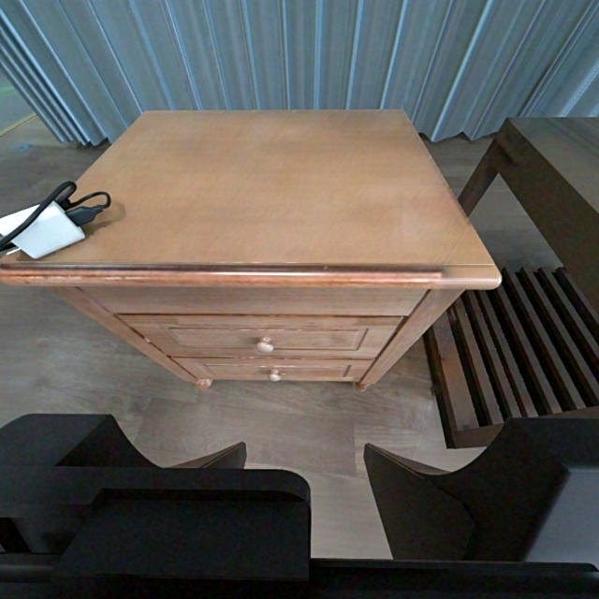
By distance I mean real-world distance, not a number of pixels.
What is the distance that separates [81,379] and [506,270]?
1.431 meters

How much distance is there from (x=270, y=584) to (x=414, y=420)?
731mm

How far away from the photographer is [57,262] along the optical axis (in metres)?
0.237

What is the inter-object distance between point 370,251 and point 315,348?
22.3 centimetres

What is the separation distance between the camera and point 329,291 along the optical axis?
270mm

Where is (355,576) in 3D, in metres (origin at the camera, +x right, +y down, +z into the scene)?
(0.007, 0.036, 0.031)

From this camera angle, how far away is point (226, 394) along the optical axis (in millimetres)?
666

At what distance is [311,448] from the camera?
593 mm

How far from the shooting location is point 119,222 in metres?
0.269

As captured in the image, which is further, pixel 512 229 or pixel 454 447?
pixel 512 229

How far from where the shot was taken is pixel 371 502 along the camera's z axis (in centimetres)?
53.5

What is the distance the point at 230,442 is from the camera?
60.2 cm

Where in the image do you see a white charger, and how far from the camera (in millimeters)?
(37, 242), 228 millimeters

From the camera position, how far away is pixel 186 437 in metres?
0.609

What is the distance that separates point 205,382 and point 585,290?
0.755m

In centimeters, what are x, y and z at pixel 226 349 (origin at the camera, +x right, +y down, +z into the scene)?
(-12.8, 8.8, 41.9)

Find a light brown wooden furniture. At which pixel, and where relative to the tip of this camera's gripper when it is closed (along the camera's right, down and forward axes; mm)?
[225,329], offset (-114, -44, 214)

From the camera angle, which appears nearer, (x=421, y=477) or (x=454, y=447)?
(x=421, y=477)

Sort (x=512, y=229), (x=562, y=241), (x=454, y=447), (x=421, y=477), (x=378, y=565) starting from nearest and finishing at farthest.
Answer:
1. (x=378, y=565)
2. (x=421, y=477)
3. (x=562, y=241)
4. (x=454, y=447)
5. (x=512, y=229)
